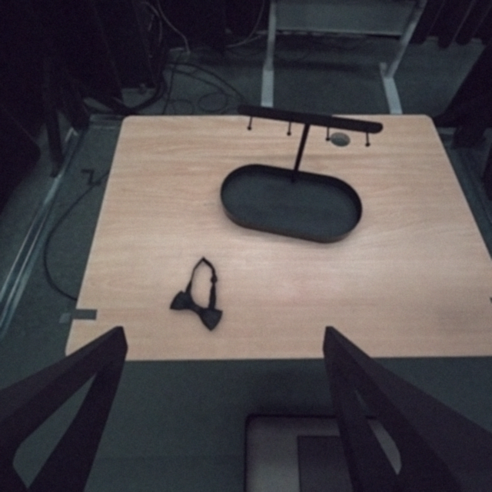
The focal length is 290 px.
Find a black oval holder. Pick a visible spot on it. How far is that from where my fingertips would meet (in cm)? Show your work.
Where the fingertips would meet: pixel (224, 336), depth ≈ 13.1 cm
Black oval holder: pixel (263, 209), depth ≈ 62.9 cm
Ahead = object depth - fingertip depth = 62.9 - 13.1 = 49.8 cm
Right of the fingertips ≈ 4.7 cm
Down from the fingertips ≈ -12.0 cm
Straight-line distance = sqrt(ahead^2 + right^2 + down^2) = sqrt(49.8^2 + 4.7^2 + (-12.0)^2) = 51.4 cm
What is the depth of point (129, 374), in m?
1.061
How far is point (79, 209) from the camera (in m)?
1.377
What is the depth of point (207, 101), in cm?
171.8
